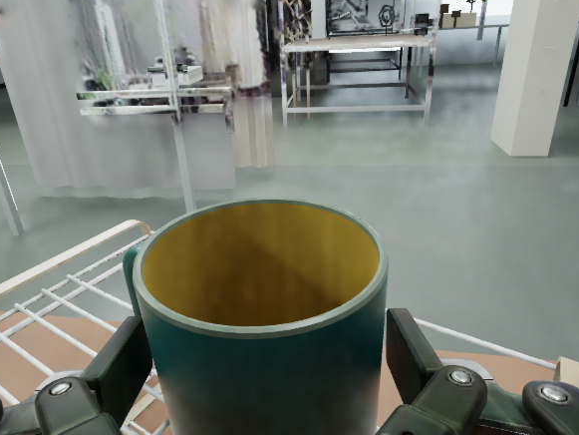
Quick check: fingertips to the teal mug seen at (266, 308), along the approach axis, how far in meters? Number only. 0.022
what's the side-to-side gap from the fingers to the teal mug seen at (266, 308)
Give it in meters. 0.002 to the left
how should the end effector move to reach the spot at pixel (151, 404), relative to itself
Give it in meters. 0.115 to the left, 0.182 down, 0.176 forward
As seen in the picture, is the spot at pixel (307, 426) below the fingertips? yes
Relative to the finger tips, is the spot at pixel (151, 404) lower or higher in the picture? lower
